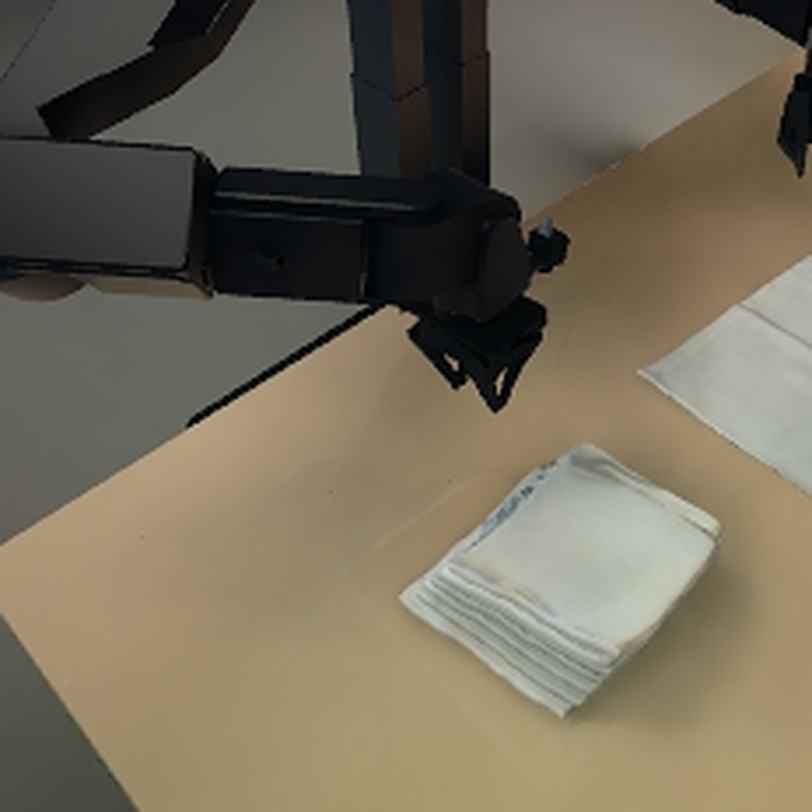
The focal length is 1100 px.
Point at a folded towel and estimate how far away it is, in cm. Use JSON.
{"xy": [565, 537], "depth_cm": 85.8}
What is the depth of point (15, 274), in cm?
69.4
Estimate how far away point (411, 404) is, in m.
1.05
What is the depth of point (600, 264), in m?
1.20
